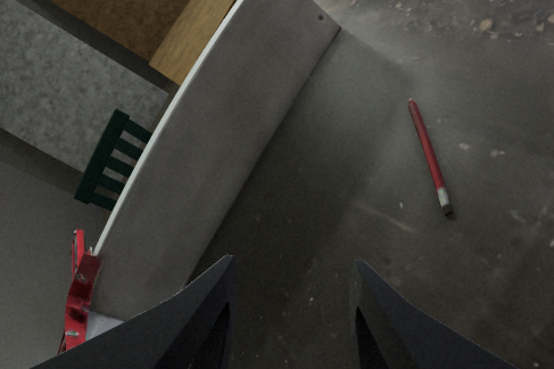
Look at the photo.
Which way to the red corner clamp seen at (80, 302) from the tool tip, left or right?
left

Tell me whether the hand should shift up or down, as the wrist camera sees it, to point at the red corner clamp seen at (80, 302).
down

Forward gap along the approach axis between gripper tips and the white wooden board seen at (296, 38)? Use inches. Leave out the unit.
14.0

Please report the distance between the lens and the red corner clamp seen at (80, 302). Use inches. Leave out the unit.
14.4

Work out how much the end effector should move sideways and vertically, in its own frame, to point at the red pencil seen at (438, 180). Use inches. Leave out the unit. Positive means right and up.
[4.1, -1.8]

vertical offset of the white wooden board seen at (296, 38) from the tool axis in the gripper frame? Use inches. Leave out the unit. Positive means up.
1.4

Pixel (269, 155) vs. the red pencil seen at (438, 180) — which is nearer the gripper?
red pencil

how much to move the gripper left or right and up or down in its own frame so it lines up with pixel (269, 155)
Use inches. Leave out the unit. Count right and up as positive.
[-1.5, -3.8]

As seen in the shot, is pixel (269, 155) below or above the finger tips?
above

